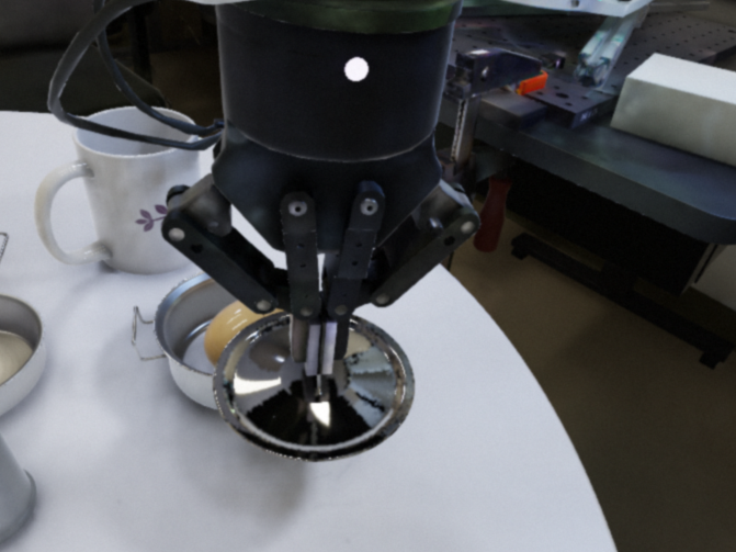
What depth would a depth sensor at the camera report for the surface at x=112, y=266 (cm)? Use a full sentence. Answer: From the viewpoint of this photo, the surface at x=112, y=266 is 43.1cm away.
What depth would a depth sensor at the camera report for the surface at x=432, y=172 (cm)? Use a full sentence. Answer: From the viewpoint of this photo, the surface at x=432, y=172 is 21.5cm away.
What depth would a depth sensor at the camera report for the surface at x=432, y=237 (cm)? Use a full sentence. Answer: From the viewpoint of this photo, the surface at x=432, y=237 is 23.4cm away.
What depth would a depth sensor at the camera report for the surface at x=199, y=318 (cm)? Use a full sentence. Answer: From the viewpoint of this photo, the surface at x=199, y=318 is 38.9cm away.
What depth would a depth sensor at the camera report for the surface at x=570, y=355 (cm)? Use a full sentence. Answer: From the viewpoint of this photo, the surface at x=570, y=355 is 147.5cm away.
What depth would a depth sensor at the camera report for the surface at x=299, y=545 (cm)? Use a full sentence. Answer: From the viewpoint of this photo, the surface at x=299, y=545 is 28.3cm away.
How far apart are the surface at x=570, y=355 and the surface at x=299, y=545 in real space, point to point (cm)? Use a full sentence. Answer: Taking depth into account, the surface at x=570, y=355 and the surface at x=299, y=545 are 131.5cm apart.
